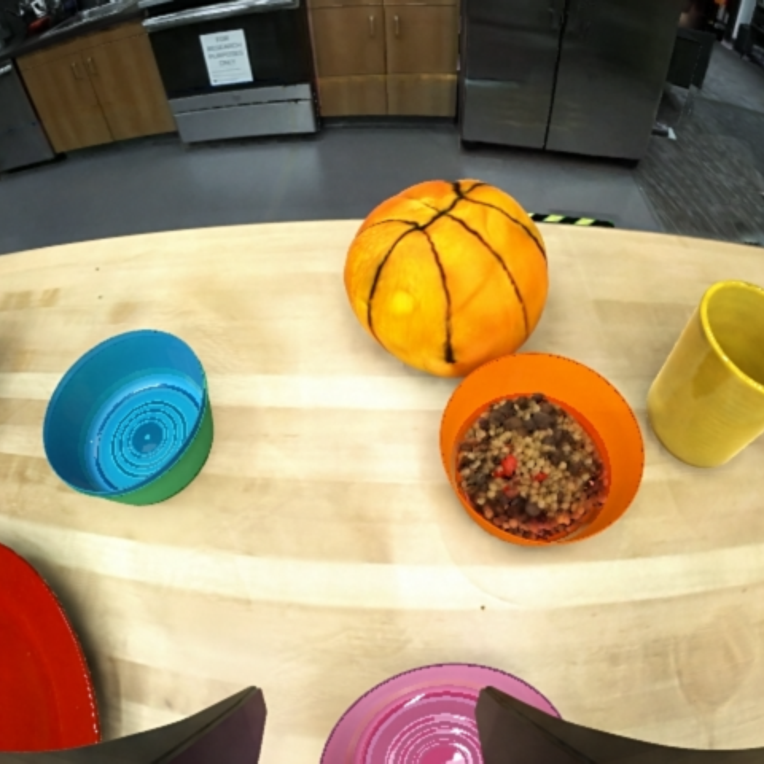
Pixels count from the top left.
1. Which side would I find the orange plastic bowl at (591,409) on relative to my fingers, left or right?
right
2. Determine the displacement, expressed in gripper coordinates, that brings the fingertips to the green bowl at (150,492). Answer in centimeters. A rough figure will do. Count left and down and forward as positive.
(13, 5, 17)
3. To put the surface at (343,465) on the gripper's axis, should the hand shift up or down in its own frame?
down
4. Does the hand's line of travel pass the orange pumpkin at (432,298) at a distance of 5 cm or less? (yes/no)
No
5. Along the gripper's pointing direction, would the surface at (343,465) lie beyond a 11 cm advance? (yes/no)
Yes
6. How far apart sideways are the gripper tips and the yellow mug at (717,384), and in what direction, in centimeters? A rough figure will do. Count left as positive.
-19
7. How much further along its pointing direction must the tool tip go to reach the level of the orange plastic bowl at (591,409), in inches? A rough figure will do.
8
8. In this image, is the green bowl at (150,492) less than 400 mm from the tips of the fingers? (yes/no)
Yes
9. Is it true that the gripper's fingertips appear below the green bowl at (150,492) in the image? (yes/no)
Yes
